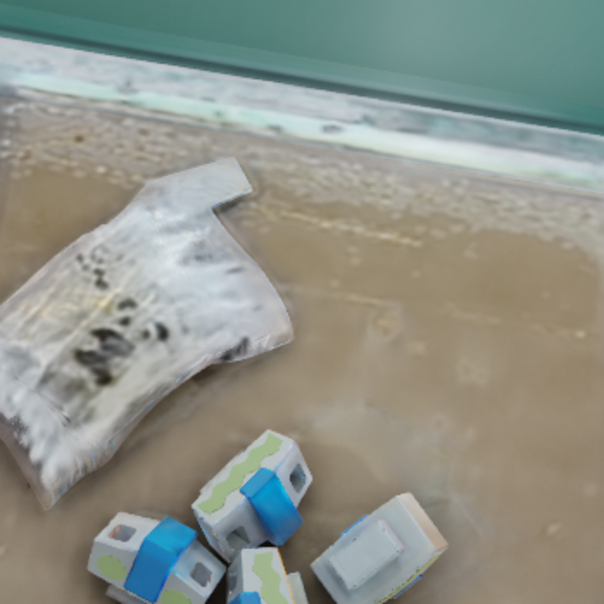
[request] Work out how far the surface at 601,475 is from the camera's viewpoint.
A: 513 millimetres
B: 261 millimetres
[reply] A: 513 millimetres
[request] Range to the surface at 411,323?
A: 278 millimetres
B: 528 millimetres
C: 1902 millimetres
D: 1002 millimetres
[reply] B: 528 millimetres
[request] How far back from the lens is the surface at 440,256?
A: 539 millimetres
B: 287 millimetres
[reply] A: 539 millimetres
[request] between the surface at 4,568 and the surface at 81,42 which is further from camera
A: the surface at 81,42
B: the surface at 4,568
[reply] A: the surface at 81,42
